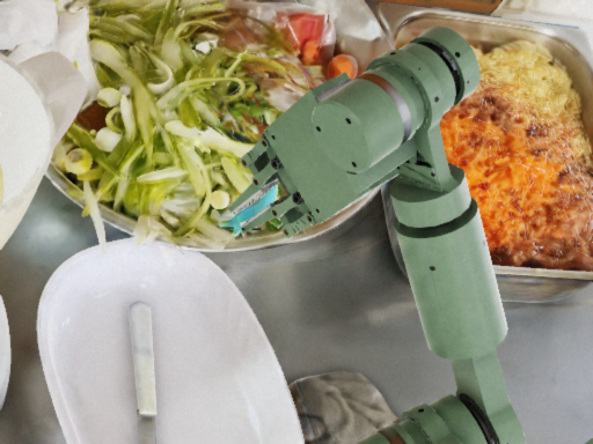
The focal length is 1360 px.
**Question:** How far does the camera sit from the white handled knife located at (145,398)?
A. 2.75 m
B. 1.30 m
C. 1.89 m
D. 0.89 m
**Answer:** B.

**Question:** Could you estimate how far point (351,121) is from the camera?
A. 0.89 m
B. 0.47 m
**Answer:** A.

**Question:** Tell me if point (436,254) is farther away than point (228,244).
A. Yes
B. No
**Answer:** B.

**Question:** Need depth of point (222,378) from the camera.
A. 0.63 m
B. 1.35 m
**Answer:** B.

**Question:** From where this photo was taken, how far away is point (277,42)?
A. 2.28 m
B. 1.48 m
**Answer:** B.

